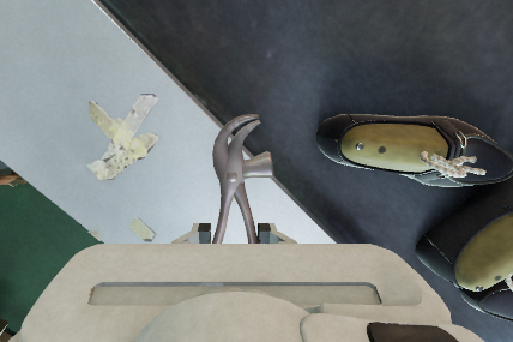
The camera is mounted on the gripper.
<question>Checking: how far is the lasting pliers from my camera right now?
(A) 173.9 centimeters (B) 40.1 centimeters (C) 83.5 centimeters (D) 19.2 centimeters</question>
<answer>(D)</answer>
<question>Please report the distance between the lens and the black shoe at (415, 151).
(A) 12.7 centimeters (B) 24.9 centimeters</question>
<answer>(B)</answer>
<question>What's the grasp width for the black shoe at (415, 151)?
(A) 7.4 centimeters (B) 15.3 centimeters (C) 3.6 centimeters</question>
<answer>(A)</answer>
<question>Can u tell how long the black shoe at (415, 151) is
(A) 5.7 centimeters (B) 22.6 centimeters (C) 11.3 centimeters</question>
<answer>(B)</answer>
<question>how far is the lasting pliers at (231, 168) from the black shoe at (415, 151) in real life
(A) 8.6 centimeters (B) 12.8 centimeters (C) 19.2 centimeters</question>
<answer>(C)</answer>
